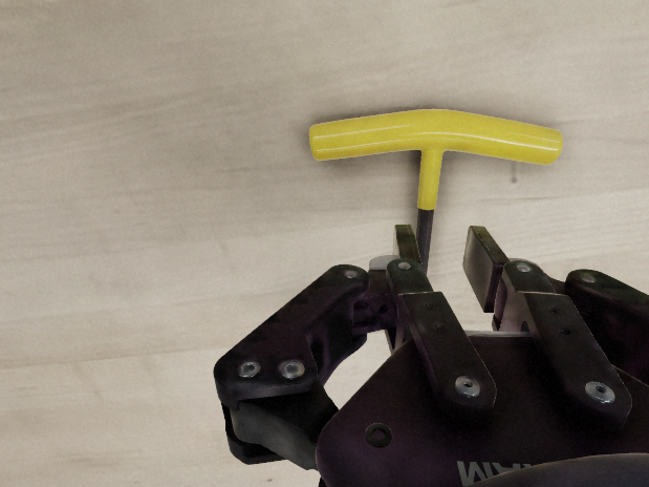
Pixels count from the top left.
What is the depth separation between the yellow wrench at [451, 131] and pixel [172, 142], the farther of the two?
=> 3.7cm
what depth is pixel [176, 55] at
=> 20.0cm
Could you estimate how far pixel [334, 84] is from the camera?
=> 19.7cm
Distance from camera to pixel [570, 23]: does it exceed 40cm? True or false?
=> false
